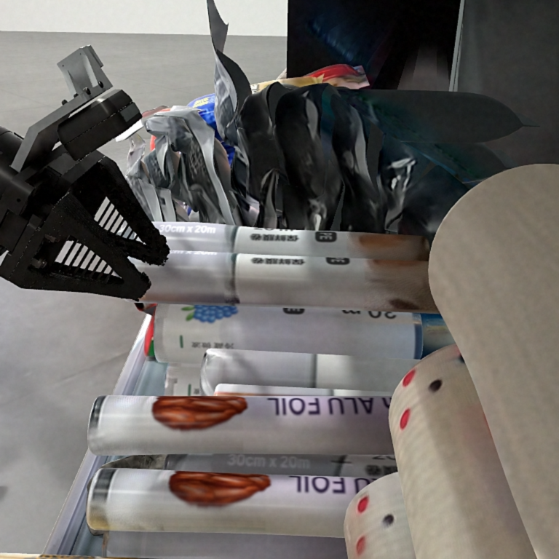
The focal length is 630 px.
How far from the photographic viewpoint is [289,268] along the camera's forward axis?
48.7 centimetres

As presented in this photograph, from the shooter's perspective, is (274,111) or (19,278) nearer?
(19,278)

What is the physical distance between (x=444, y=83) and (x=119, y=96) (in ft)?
3.682

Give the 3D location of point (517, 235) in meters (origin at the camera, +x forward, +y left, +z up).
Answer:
(0.190, -0.071, 0.013)

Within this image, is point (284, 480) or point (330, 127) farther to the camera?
point (330, 127)

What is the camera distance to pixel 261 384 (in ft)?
1.493

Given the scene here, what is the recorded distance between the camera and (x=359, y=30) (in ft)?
4.381

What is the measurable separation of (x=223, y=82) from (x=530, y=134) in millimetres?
420

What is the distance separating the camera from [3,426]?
0.807 meters

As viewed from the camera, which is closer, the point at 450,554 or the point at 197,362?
the point at 450,554

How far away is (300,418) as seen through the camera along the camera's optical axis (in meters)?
0.375

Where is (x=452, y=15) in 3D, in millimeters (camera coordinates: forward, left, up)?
(1299, -355, 542)

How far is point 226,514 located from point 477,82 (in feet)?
2.885

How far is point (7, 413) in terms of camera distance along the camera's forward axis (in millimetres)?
830

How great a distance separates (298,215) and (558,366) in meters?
0.464

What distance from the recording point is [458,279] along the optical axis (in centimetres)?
20.9

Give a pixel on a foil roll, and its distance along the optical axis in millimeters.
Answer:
(134, 432), 369 millimeters

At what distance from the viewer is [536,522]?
0.134 meters
